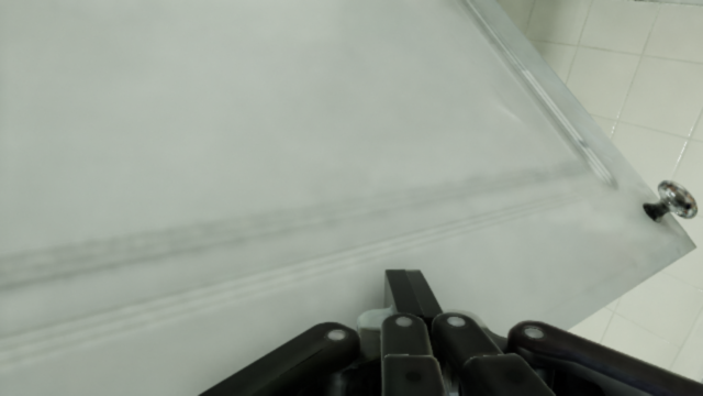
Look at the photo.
Q1. Need to know if the surface at [623, 237] is further from the camera than the surface at [136, 132]. True or false?
A1. true

Q2. Tell me the distance from the camera to the surface at [182, 142]. (in meters) A rough figure will do. Digits only.
A2. 0.17

Q3. which of the surface at [313, 169] and the surface at [529, 62] does the camera see from farther away
A3. surface at [529, 62]

Q4. In this photo, does the surface at [214, 80] lie less than 0.38 m from the point the shot was taken from? True or false?
A4. true

